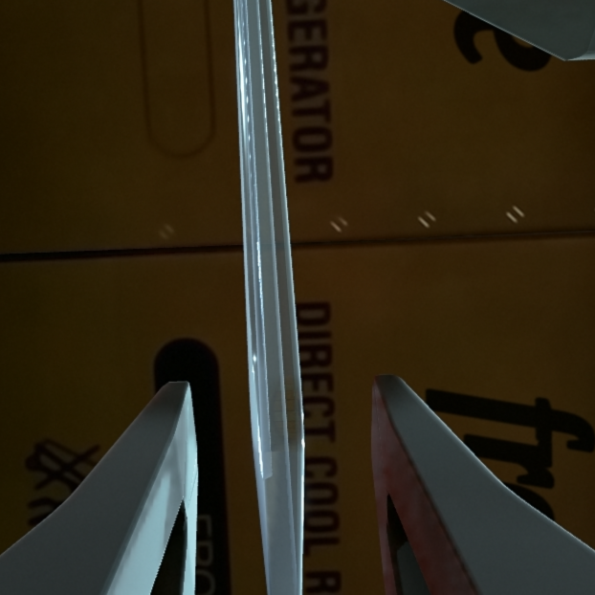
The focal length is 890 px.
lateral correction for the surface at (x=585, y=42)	6 cm to the right
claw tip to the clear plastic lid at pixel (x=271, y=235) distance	3 cm
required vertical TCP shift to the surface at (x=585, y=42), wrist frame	2 cm up
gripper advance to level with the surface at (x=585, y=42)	8 cm
